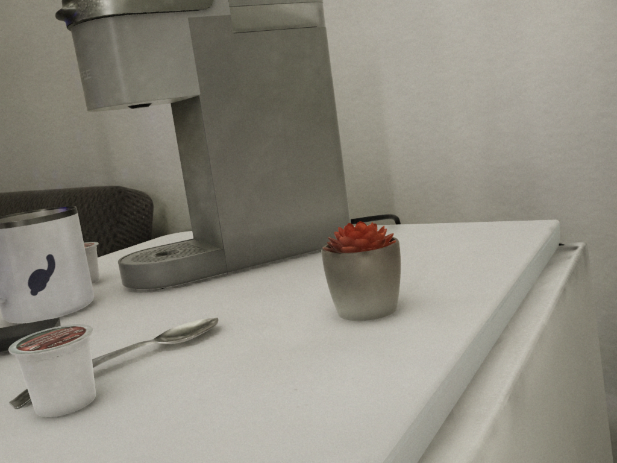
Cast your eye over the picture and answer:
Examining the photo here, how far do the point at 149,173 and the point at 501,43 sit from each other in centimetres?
75.6

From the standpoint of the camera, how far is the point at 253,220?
2.249 feet

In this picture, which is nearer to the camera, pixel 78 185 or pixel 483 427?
pixel 483 427

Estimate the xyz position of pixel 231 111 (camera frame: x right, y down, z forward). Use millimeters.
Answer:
(-82, -128, 660)

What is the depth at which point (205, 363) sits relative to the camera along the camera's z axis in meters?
0.431

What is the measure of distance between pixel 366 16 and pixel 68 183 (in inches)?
32.78

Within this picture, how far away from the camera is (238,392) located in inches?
14.85

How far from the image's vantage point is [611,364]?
92.4cm

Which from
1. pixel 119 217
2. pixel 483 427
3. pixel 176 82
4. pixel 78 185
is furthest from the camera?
pixel 78 185

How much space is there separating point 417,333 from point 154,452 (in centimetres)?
19.7

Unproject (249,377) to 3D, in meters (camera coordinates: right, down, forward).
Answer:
(-0.038, 0.093, 0.398)

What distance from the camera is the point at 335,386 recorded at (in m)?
0.367

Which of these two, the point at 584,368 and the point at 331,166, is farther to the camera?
the point at 331,166

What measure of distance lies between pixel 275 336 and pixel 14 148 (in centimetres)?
129.7

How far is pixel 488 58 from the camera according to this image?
3.000 feet

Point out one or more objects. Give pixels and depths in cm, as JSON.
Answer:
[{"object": "coffee pod", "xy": [67, 380], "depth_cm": 37.5}, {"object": "succulent", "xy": [363, 269], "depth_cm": 45.7}, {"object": "silver spoon", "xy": [182, 333], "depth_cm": 49.4}]

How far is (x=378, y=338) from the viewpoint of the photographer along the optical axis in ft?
1.423

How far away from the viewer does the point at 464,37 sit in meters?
0.925
